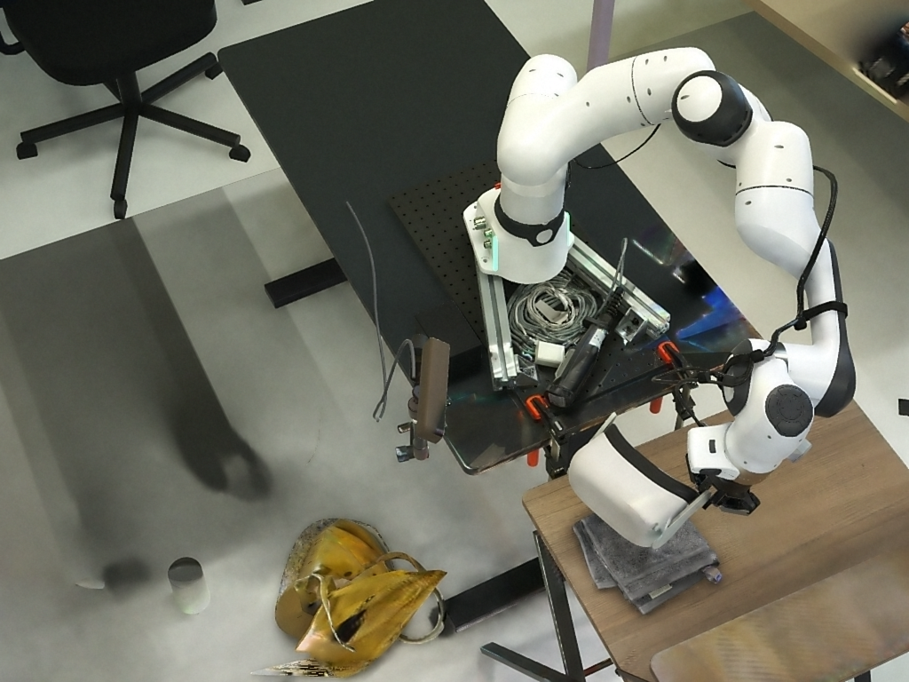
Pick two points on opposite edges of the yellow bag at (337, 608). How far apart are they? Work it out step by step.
True size ≈ 33.9 cm
Endpoints: (279, 589), (433, 639)
Apparent size = sqrt((433 - 279)^2 + (639 - 589)^2) = 162 px
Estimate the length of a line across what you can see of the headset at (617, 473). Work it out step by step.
True size ≈ 19.2 cm
Endpoints: (584, 445), (680, 525)
Apparent size = sqrt((680 - 584)^2 + (525 - 445)^2) = 125 px
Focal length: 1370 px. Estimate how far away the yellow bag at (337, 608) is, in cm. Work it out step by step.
Depth = focal length * true size / apparent size = 1370 * 33.9 / 162 = 286.7 cm
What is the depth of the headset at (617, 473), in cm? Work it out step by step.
Depth = focal length * true size / apparent size = 1370 * 19.2 / 125 = 210.4 cm
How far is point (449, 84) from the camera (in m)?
2.901
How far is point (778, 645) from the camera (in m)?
2.006
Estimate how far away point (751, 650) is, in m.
2.000
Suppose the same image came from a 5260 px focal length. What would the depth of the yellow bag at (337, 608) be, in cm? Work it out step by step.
Depth = focal length * true size / apparent size = 5260 * 33.9 / 162 = 1100.7 cm
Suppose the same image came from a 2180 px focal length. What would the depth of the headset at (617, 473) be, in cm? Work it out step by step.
Depth = focal length * true size / apparent size = 2180 * 19.2 / 125 = 334.8 cm
